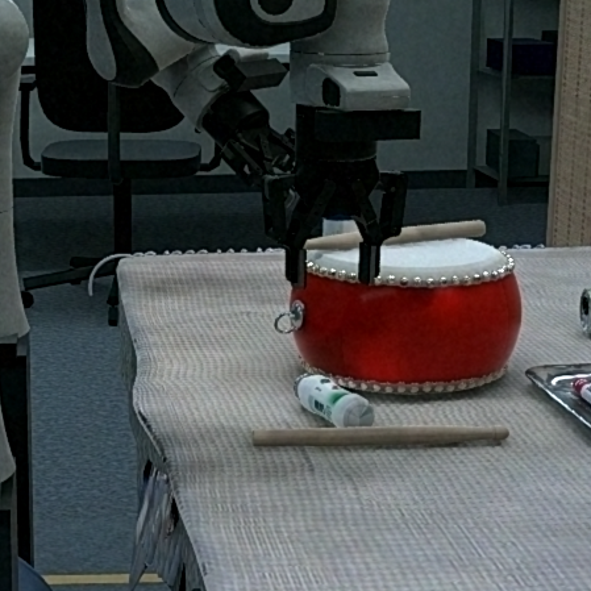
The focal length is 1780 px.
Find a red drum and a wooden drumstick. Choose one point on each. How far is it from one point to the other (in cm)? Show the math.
Red drum: at (419, 298), depth ≈ 173.1 cm
Wooden drumstick: at (328, 440), depth ≈ 159.4 cm
Gap across the image ≈ 16.0 cm
Depth gap = 173.1 - 159.4 = 13.7 cm
Total distance = √(gap across the image² + depth gap²) = √(16.0² + 13.7²) = 21.1 cm
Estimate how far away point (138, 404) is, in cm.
172.7
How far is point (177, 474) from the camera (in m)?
1.514
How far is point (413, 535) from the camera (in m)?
1.381
